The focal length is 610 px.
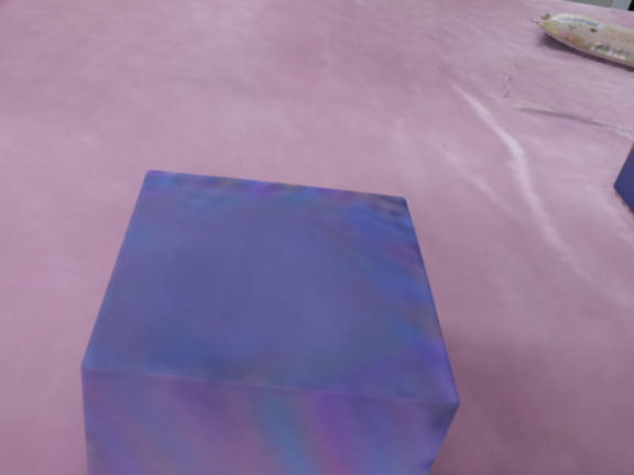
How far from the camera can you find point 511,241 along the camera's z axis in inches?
11.56

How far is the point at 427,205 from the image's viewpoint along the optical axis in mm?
309

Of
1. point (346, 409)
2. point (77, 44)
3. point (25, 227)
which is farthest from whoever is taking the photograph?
point (77, 44)

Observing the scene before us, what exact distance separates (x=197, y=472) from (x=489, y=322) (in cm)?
15.6

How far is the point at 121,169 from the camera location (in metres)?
0.292

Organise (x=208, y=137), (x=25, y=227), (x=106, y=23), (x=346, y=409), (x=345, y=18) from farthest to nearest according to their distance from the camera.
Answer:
(x=345, y=18), (x=106, y=23), (x=208, y=137), (x=25, y=227), (x=346, y=409)

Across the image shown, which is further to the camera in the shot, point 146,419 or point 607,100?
point 607,100

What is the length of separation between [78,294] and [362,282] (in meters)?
0.133

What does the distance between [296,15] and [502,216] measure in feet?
1.005

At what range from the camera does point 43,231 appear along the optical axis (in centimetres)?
24.6

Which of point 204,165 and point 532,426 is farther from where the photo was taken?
point 204,165

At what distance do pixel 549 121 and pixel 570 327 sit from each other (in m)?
0.214

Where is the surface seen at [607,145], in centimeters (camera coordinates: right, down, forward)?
(18.7, -5.9, 40.2)

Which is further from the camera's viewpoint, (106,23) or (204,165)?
(106,23)

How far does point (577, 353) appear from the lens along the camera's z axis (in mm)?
238

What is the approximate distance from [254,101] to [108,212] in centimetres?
14.5

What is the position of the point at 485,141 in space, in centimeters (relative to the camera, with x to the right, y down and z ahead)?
(10.4, -5.9, 38.0)

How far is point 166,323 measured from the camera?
11.2 centimetres

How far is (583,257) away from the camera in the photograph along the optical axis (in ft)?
0.958

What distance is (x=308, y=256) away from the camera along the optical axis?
13.4 cm

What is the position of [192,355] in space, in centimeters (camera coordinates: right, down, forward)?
(-2.2, 2.1, 10.6)

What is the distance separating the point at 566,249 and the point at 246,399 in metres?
0.231

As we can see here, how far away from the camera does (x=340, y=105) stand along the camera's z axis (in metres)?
0.392
